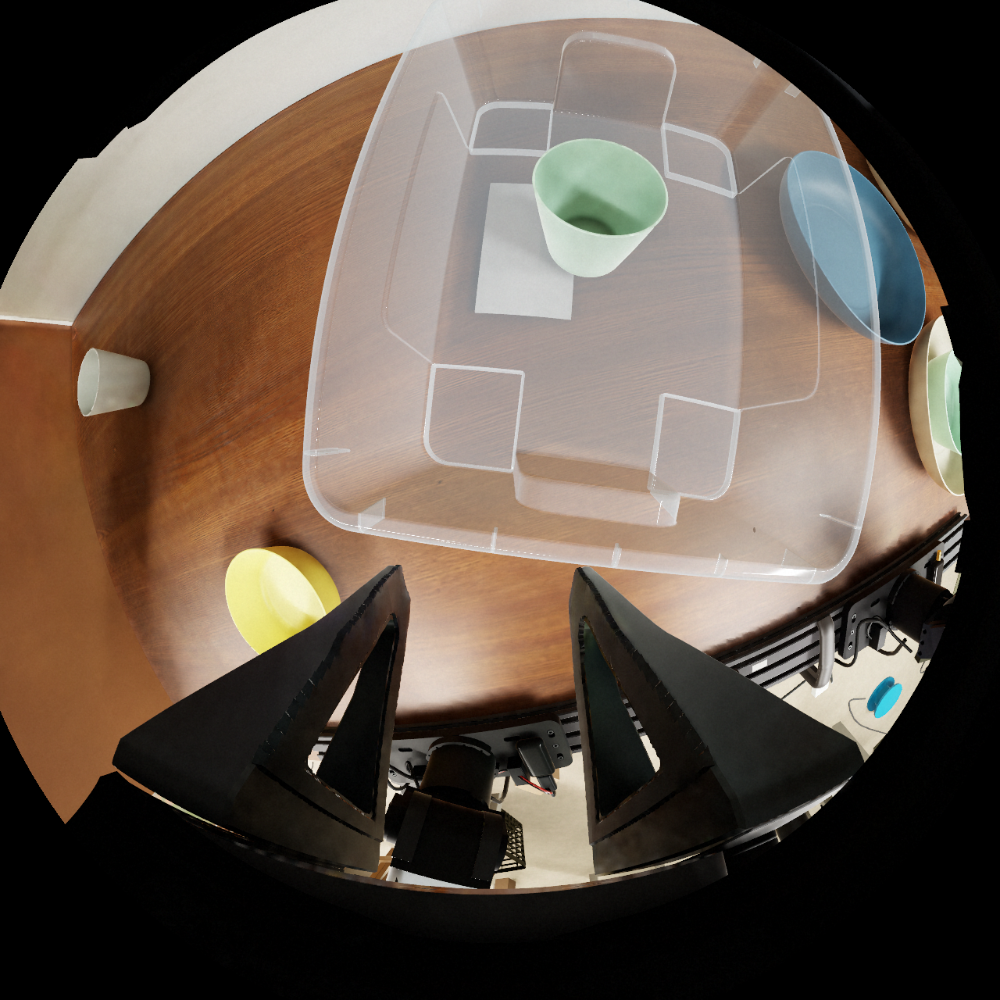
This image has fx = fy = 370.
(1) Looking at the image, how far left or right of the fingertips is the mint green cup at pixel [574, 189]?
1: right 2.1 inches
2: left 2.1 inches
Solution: 1
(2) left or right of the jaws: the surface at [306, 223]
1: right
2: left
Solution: 2
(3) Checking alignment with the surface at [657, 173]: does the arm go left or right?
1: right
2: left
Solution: 1
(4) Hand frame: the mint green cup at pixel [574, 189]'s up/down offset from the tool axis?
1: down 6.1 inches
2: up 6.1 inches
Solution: 2
